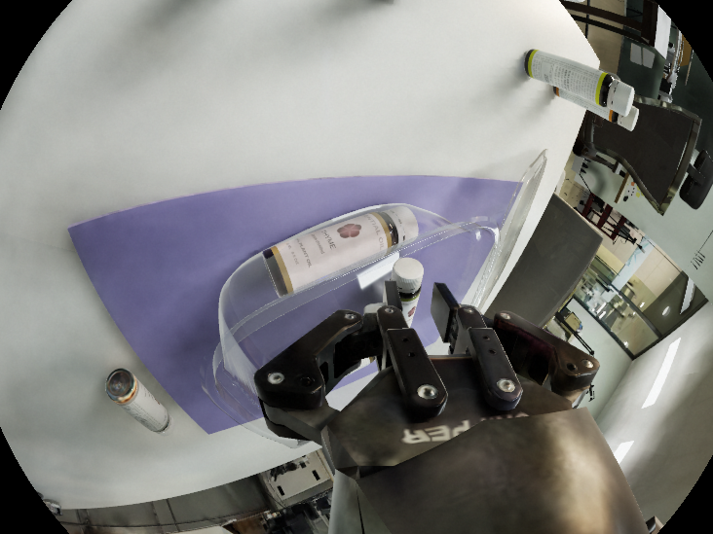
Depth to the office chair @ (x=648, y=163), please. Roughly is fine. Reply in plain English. It's roughly 66 cm from the lens.
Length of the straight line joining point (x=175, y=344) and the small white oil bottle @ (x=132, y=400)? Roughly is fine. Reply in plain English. Roughly 5 cm.
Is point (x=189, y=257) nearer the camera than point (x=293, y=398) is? nope
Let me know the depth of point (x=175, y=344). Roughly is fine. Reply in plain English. About 13 cm.
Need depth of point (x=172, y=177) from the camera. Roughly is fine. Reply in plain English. 8 cm from the camera.
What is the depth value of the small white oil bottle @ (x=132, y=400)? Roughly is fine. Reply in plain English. I'd estimate 11 cm.
